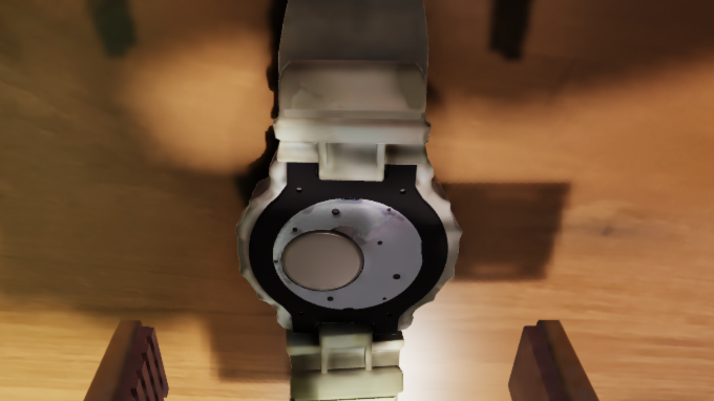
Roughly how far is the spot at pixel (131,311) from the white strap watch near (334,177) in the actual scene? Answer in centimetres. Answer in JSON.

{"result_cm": 8.7}

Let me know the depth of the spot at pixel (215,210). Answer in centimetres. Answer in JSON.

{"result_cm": 16.1}

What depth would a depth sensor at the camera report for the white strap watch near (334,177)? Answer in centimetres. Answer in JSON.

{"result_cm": 13.2}

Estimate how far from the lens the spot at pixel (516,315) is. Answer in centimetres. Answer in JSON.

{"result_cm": 18.7}

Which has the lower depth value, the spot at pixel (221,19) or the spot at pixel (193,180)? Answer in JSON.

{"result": "spot at pixel (221,19)"}

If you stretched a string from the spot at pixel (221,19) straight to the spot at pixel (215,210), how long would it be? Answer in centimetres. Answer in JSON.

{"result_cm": 5.1}

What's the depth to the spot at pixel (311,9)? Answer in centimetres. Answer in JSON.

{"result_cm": 12.2}

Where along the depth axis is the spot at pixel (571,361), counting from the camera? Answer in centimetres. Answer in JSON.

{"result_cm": 11.8}

